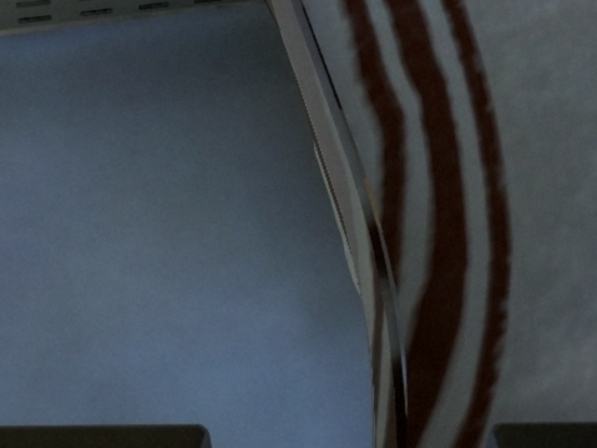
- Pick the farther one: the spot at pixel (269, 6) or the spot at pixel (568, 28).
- The spot at pixel (269, 6)
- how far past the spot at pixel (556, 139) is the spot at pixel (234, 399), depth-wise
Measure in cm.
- 26.3 cm
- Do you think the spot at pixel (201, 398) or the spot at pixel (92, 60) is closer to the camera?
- The spot at pixel (201, 398)
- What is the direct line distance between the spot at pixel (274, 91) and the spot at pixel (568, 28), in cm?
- 38.3 cm
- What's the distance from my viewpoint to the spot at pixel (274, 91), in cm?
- 49.1 cm
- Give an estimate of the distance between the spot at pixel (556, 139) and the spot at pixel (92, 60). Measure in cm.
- 41.2 cm
